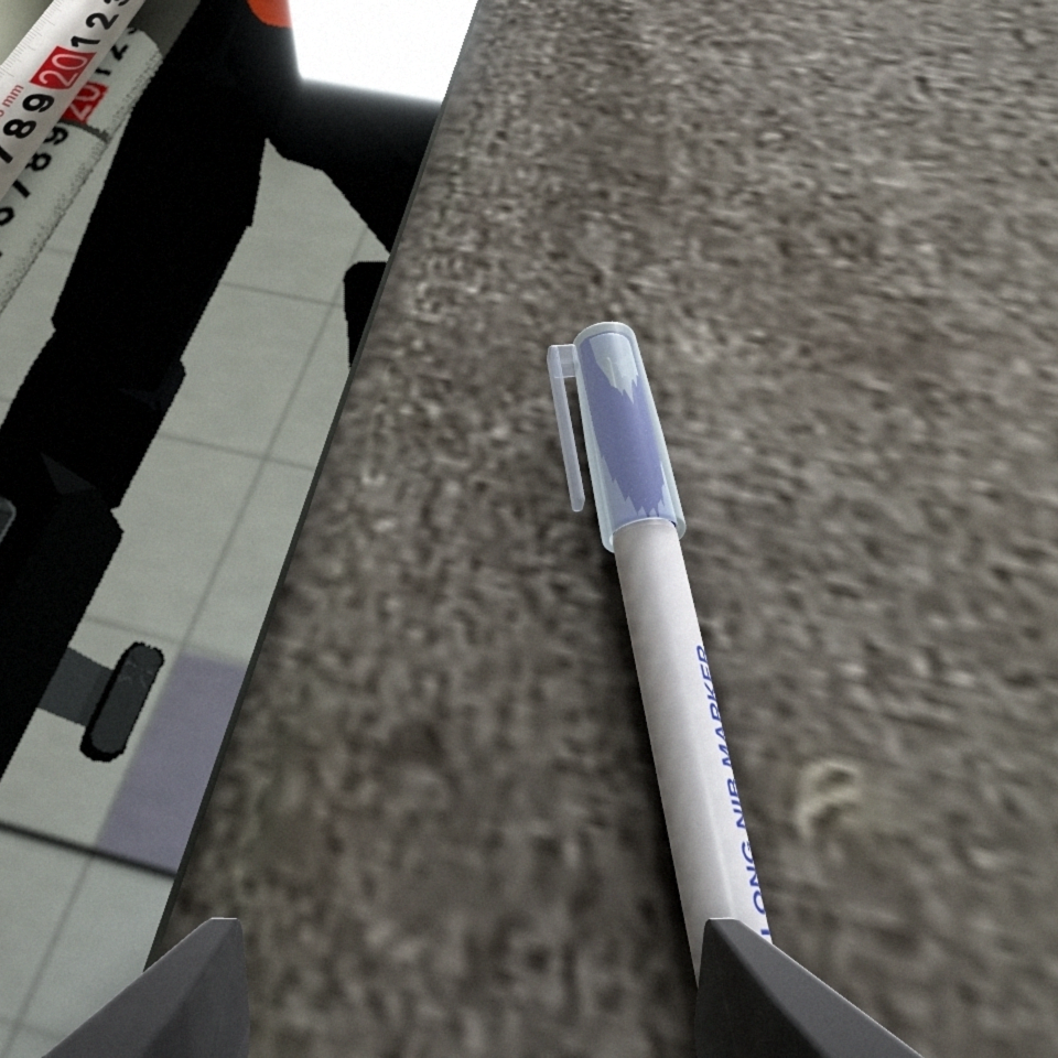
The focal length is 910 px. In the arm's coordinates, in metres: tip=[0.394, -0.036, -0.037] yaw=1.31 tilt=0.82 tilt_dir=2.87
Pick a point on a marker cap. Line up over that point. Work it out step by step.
Marker cap: at (617, 364)
Where the gripper would land: (465, 996)
Error right in the picture: about 0.027 m
Error up in the picture: about 0.096 m
Picture right, in the arm's axes = (cos(yaw), sin(yaw)) = (cos(1.31), sin(1.31)) = (0.258, 0.966)
Picture up, in the arm's axes = (-sin(yaw), cos(yaw)) = (-0.966, 0.258)
Move = error right * picture right + error up * picture up = 0.027 * (0.258, 0.966) + 0.096 * (-0.966, 0.258) = (-0.086, 0.051) m
Target = tip + move = (0.394, -0.036) + (-0.086, 0.051) = (0.308, 0.015) m
Distance to move = sqrt((-0.086)^2 + 0.051^2) = 0.100 m
Already lined up (within 0.02 m)? 0.100 >= 0.02, so no
